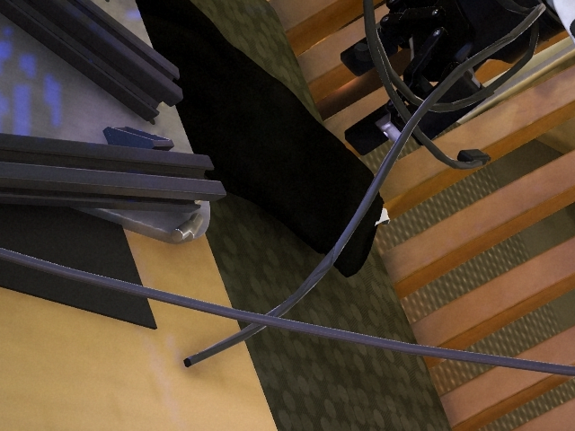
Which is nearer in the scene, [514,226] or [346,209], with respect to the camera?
[346,209]

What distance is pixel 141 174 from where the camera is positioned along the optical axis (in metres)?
1.20

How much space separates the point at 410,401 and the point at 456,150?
0.22 m

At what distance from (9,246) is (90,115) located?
14.3cm

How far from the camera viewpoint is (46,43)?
1.25m

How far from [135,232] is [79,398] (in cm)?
15.3

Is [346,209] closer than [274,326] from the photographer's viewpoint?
No

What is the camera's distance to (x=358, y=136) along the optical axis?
164.5 cm

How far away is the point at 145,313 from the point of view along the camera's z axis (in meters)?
1.20

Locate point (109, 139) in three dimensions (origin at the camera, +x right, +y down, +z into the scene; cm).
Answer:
(-9.2, -3.9, 125.0)

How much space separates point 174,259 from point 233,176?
0.42 metres

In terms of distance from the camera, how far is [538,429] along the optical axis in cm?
182.0

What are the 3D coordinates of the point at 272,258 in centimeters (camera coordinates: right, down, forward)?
(-1.1, 3.0, 172.4)

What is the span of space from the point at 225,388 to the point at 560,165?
68.2 centimetres

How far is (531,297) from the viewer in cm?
184.9

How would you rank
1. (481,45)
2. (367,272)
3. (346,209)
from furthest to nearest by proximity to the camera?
(367,272)
(346,209)
(481,45)

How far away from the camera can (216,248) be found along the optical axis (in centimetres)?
166.0

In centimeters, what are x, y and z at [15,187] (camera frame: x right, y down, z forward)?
(-12.4, -1.3, 110.6)

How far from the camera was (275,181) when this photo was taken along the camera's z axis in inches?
66.68

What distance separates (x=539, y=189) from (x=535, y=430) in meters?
0.19

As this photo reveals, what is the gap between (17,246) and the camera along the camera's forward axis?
3.721ft

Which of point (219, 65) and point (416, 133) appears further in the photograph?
point (219, 65)

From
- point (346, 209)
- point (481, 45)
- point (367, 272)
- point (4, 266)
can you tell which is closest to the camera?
point (4, 266)
